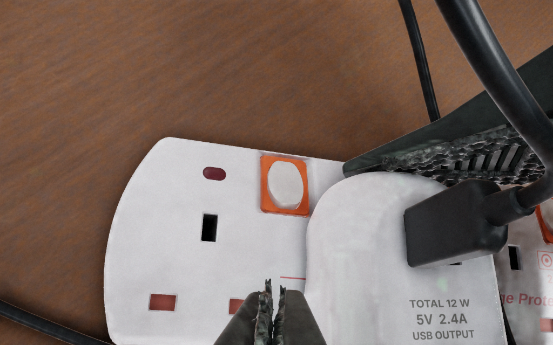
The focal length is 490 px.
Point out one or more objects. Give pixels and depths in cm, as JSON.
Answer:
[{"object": "large usb plug", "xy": [479, 228], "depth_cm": 9.6}, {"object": "black charging cable", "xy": [534, 121], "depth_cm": 6.0}]

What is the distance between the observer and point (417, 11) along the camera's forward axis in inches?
9.17

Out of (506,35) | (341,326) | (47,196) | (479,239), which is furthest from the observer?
(506,35)

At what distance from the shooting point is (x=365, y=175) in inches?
5.58

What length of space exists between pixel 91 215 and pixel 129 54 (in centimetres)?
6.3

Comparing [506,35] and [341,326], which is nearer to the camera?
[341,326]

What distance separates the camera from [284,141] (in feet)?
0.629

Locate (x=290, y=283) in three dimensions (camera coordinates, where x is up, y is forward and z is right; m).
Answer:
(-0.033, 0.146, 0.004)

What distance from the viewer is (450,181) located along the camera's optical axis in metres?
0.163

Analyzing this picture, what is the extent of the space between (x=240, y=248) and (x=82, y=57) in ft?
0.310

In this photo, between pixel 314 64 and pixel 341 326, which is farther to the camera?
pixel 314 64

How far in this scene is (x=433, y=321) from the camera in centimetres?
11.9

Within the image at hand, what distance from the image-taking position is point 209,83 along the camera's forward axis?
190 millimetres

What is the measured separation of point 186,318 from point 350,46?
138mm

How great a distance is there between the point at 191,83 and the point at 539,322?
0.151 m

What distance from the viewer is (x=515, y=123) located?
61 mm

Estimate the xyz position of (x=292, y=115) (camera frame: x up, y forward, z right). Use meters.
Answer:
(0.023, 0.196, 0.007)

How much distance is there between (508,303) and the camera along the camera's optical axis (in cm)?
16.6
